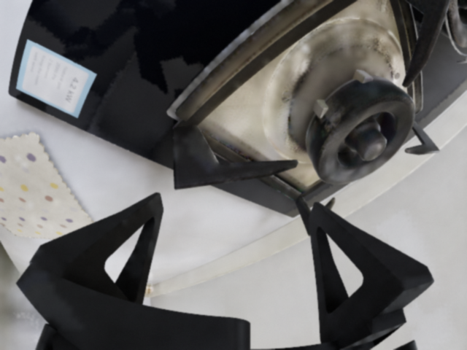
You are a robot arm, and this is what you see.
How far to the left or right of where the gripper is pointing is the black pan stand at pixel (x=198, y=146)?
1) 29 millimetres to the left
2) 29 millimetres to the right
1
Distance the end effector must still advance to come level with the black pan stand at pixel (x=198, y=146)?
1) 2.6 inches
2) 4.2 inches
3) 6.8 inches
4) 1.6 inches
4
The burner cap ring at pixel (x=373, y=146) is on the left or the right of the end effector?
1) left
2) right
2
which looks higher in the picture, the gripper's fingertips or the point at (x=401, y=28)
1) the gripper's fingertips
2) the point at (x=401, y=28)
2
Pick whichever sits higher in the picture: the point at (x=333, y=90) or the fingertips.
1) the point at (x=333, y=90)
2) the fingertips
1
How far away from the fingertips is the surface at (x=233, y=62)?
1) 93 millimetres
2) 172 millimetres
1
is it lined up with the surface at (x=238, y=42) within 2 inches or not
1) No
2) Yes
1
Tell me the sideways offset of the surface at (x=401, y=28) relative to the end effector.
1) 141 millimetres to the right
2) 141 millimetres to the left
1
